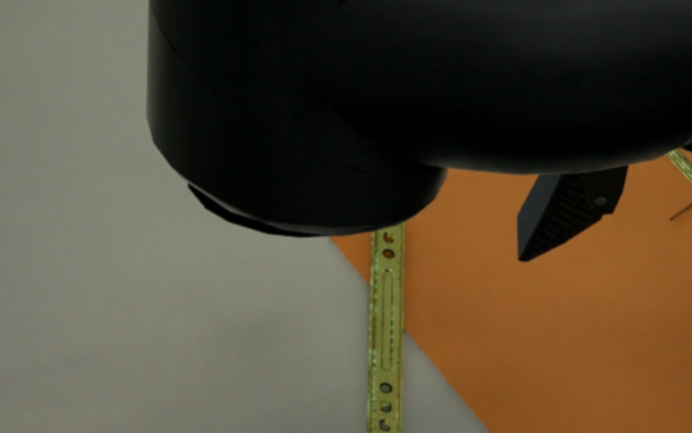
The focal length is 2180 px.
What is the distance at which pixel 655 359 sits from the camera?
1.056 meters

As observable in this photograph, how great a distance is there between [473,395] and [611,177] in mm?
137

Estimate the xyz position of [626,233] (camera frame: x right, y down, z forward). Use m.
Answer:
(0.143, 0.009, 1.109)

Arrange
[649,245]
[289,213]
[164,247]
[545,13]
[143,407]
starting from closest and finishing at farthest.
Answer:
[545,13] → [289,213] → [143,407] → [164,247] → [649,245]

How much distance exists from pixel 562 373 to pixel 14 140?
285mm

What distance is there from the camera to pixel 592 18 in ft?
1.566

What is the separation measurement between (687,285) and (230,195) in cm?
62.1

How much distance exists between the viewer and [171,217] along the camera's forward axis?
3.408 feet

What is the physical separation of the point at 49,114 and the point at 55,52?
0.145 ft

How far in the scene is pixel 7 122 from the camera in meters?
1.052

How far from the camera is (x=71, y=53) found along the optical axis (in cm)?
109.5

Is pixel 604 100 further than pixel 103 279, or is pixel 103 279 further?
pixel 103 279

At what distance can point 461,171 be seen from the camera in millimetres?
1108

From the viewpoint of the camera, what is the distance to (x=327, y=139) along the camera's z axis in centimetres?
49.6

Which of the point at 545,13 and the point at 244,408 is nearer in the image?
the point at 545,13

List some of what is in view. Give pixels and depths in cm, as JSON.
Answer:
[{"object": "gold metal bar", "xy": [382, 374], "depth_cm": 100.3}]

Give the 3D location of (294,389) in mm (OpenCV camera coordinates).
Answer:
(-23, 79, 989)

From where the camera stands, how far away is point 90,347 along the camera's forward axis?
974 millimetres
